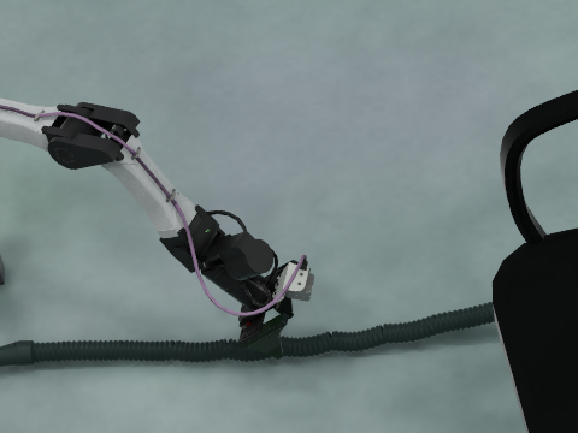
Tell me the distance between the camera and the dark vacuum hose seen at (24,357). -> 4.36 metres
What's the range from the camera to the spot at pixel (508,278)? -> 3.78 metres
need distance the dark vacuum hose seen at (24,357) to the spot at pixel (508,278) -> 0.98 metres
Please report the distance between the lens and the spot at pixel (552,377). -> 3.65 metres
what's the real distance the spot at pixel (104,152) to the spot at pixel (568,410) -> 0.88 metres
